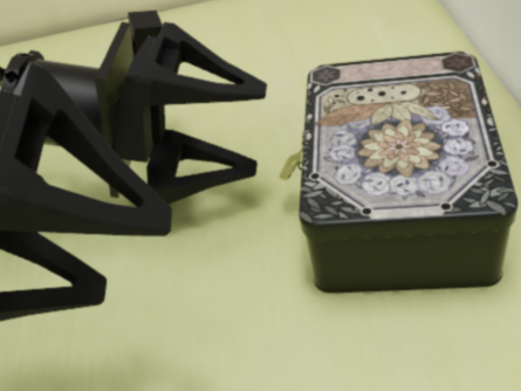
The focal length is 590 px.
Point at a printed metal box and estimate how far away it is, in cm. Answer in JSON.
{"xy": [398, 175], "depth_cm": 36.4}
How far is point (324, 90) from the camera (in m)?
0.436
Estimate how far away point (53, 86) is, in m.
0.224
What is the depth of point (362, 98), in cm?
42.2
